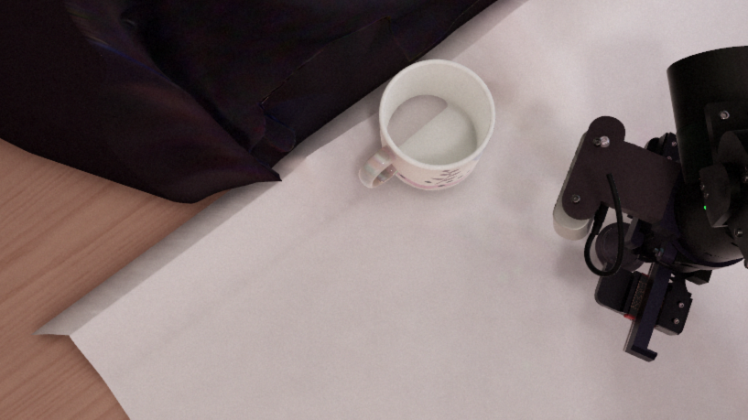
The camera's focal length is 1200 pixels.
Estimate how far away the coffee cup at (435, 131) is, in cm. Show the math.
Real size ≈ 8.0 cm
Edges: (379, 114), (486, 147)
Size in the image = √((486 − 379)² + (147 − 114)²) = 112 px
Depth = focal length × real size ÷ size in the image = 1200 × 8.0 ÷ 112 = 85.7 cm
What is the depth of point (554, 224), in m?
0.740
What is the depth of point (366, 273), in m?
0.918
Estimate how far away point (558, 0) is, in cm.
94.6
